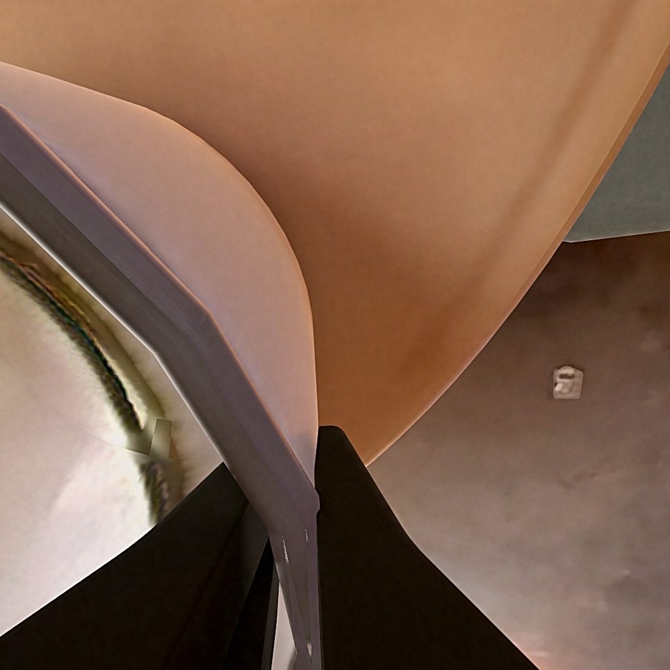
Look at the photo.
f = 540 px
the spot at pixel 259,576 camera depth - 7 cm.
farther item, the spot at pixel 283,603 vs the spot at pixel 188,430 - The spot at pixel 188,430.
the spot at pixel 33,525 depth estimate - 13 cm.
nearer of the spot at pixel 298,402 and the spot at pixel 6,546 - The spot at pixel 298,402.
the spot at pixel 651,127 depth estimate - 36 cm.
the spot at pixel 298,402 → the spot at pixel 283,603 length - 3 cm.
